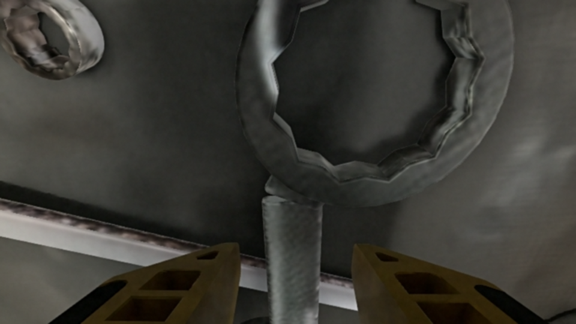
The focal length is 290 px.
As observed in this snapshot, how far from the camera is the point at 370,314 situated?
0.08 meters

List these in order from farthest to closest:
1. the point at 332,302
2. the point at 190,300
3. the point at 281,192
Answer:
the point at 332,302
the point at 281,192
the point at 190,300

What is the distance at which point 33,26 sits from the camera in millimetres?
76

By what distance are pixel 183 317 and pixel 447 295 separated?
5.4 centimetres

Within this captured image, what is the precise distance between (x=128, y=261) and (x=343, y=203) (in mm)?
88

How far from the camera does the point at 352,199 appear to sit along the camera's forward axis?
7.9cm

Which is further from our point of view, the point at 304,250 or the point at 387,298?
the point at 304,250

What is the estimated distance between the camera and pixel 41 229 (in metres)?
0.10

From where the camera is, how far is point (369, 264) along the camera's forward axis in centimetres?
7.8

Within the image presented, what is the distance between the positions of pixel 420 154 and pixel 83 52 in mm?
91

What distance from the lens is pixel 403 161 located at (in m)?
0.08

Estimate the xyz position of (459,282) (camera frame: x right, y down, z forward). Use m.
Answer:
(0.040, 0.028, 0.067)

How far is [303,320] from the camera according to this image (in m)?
0.12

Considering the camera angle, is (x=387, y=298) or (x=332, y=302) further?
(x=332, y=302)

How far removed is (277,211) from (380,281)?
41mm

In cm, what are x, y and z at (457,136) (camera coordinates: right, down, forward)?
(4.3, -0.7, 7.4)

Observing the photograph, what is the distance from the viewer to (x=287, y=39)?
0.06m

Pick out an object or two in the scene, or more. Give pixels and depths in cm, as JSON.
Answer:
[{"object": "long steel ring spanner", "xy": [117, 243], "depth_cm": 10.6}, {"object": "loose steel spanner", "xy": [292, 235], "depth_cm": 10.3}]
